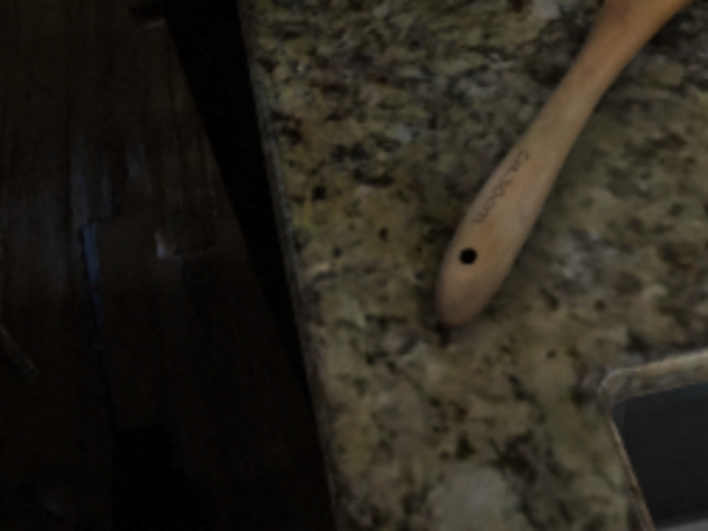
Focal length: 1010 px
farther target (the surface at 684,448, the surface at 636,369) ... The surface at 684,448
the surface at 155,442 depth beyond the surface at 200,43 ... 0.534 m
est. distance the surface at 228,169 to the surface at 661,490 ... 0.460 m
